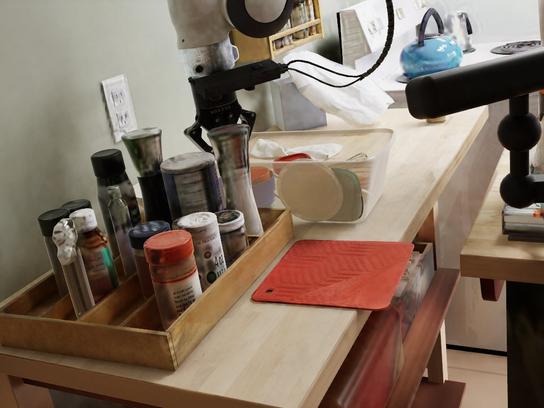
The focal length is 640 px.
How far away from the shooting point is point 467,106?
1.452 ft

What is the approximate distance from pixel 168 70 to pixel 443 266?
1.173 metres

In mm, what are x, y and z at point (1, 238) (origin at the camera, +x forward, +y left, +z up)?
(956, 405, -52)

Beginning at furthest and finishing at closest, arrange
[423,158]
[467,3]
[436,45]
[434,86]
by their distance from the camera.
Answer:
[467,3] → [436,45] → [423,158] → [434,86]

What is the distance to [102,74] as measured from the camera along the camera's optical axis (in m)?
1.141

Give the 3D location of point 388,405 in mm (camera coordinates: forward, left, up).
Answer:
(1217, -221, -384)

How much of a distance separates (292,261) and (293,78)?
0.749 metres

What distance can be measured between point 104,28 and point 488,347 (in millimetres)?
1605

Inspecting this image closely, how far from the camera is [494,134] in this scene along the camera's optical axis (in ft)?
6.008

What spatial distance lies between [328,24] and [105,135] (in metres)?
1.161

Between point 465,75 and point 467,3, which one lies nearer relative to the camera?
point 465,75

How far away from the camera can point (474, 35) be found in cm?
267.3

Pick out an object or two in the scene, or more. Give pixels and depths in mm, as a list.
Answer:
- blue kettle (418,57): 1942 mm
- red mat (363,289): 830 mm

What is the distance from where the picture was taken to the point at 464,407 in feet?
6.250

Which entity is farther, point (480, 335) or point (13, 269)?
point (480, 335)

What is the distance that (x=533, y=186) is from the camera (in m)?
0.485

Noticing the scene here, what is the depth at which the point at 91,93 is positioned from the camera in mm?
1116

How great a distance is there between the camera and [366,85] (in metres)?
1.580
